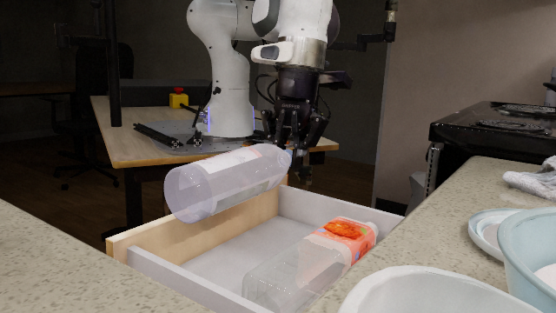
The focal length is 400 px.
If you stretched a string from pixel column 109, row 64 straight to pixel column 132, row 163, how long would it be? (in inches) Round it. 19 inches
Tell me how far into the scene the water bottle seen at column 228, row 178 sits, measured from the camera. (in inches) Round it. 23 inches
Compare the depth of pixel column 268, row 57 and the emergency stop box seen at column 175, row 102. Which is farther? The emergency stop box seen at column 175, row 102
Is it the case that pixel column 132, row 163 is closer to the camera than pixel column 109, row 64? Yes
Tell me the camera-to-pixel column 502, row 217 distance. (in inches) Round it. 21 inches
